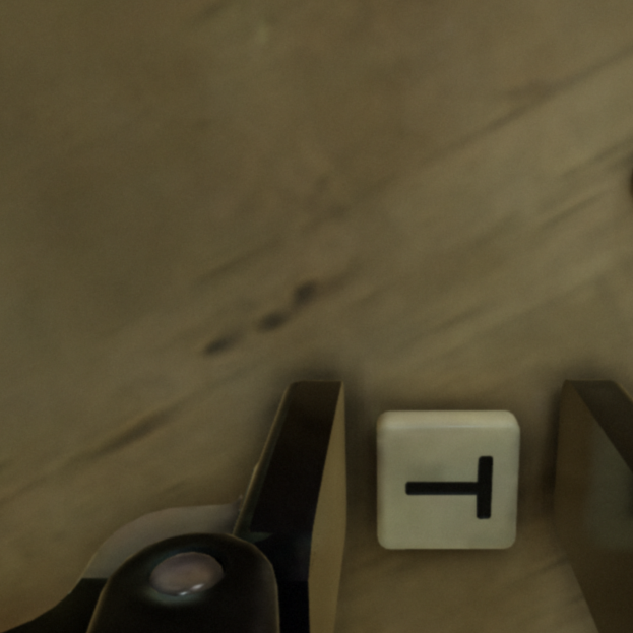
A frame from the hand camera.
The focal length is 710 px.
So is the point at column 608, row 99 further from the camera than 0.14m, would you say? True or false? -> false
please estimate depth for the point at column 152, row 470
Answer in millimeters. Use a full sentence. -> Seen from the camera, the point at column 152, row 470 lies at a depth of 103mm.
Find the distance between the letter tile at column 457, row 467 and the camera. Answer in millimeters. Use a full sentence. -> Seen from the camera, the letter tile at column 457, row 467 lies at a depth of 93mm.
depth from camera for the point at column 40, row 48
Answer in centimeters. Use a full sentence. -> Relative to the camera, the point at column 40, row 48 sits at a depth of 8.9cm.
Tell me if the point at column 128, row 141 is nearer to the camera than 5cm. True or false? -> false
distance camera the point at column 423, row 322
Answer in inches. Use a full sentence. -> Relative to the camera, the point at column 423, row 322 sits at a depth of 3.7in.
